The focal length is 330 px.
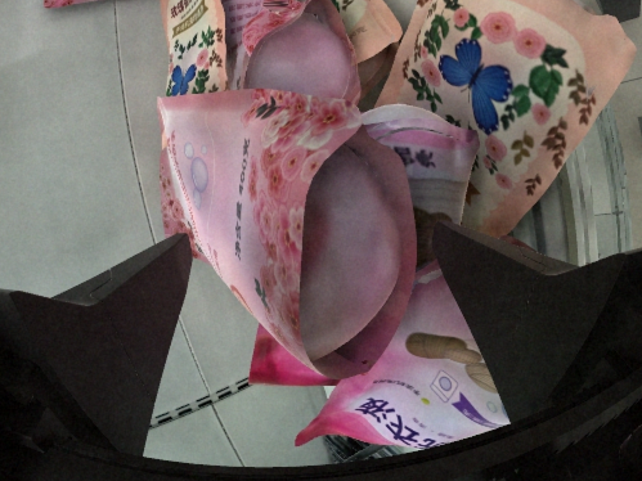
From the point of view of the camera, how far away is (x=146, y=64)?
0.28m

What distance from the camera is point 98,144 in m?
0.26

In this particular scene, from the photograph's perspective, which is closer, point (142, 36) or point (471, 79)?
point (471, 79)

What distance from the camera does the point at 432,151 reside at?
0.381ft

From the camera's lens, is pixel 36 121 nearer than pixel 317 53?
No

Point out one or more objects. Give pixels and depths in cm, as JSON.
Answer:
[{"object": "pink pouch", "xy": [308, 212], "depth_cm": 8.9}]

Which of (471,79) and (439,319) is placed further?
(439,319)

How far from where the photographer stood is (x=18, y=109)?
7.94 inches

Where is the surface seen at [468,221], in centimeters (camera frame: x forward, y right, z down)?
(16.3, 8.0, -0.9)

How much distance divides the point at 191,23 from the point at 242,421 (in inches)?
16.03

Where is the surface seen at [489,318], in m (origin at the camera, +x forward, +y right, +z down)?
(0.084, 0.049, 0.023)

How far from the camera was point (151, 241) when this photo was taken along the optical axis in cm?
29.0

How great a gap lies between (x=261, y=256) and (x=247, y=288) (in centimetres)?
2.4

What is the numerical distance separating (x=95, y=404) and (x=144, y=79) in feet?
1.11

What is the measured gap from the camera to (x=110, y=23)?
0.821ft

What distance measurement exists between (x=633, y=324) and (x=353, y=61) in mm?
168

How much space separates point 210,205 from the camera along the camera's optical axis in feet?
0.49

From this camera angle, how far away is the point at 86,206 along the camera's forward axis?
25.2 centimetres
